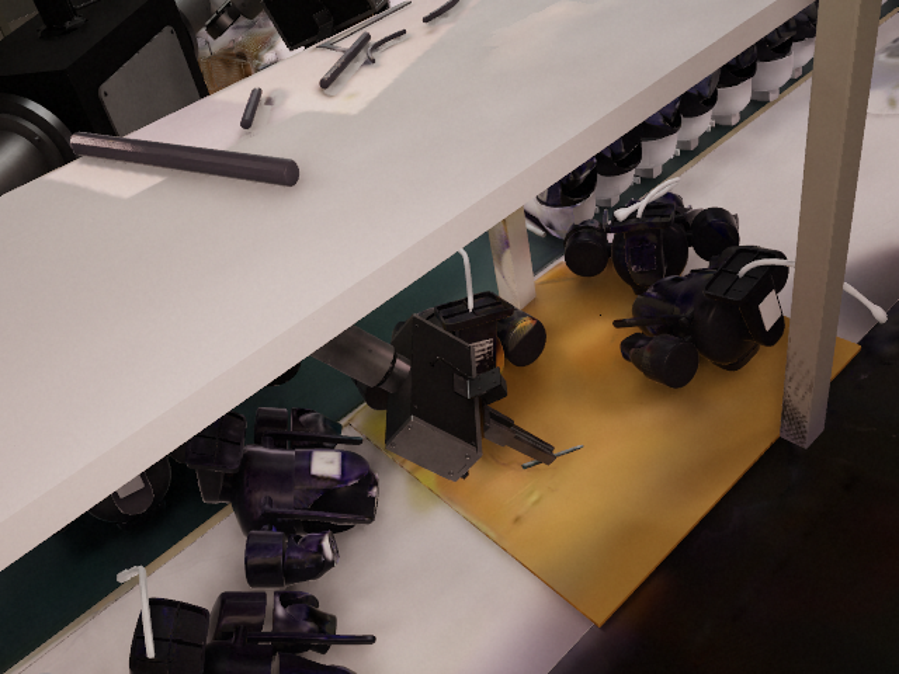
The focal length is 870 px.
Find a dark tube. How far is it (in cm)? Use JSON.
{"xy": [201, 159], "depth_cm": 63.3}
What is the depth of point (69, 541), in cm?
103.9
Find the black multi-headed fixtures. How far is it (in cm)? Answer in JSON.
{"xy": [726, 327], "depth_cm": 99.2}
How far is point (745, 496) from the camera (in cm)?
92.2
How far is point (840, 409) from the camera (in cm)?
98.9
